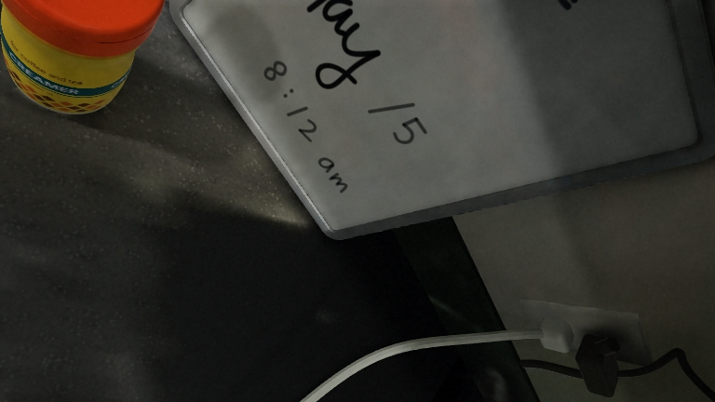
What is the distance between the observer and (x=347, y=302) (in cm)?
47.5

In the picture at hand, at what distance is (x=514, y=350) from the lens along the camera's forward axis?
0.51m

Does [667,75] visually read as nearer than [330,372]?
Yes

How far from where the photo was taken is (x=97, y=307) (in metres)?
0.32

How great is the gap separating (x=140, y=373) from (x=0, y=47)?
0.27m

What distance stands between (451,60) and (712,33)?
149mm

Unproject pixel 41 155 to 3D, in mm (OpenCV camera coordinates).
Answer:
(-242, -35, 299)

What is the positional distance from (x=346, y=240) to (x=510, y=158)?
23.1cm

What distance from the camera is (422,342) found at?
15.87 inches

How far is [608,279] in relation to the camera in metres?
0.36

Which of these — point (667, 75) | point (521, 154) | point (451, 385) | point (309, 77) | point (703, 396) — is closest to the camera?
point (667, 75)

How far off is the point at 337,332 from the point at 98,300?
0.25 meters

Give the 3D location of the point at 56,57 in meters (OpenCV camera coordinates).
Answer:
(-0.163, -0.078, 0.212)

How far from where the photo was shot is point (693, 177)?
27.2cm

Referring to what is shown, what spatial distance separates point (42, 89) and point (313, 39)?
192 millimetres

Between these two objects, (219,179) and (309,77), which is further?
(219,179)

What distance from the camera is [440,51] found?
284mm

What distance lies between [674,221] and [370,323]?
0.33 meters

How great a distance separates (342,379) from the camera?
381 mm

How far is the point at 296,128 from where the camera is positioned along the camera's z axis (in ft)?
1.25

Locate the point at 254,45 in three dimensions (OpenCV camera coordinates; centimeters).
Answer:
(-9.1, -13.8, 34.5)

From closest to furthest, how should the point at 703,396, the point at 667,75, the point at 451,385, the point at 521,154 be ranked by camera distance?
1. the point at 667,75
2. the point at 521,154
3. the point at 703,396
4. the point at 451,385

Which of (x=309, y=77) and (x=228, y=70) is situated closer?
(x=309, y=77)
